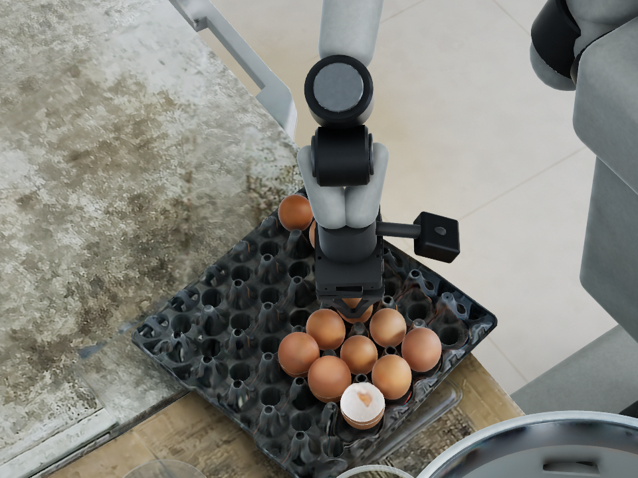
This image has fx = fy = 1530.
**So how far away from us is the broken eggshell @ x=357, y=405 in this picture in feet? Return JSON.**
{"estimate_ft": 5.1}

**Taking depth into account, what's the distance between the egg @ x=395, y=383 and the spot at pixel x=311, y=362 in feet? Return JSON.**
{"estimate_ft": 0.3}

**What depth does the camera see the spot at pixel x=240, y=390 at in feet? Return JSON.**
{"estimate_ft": 5.1}

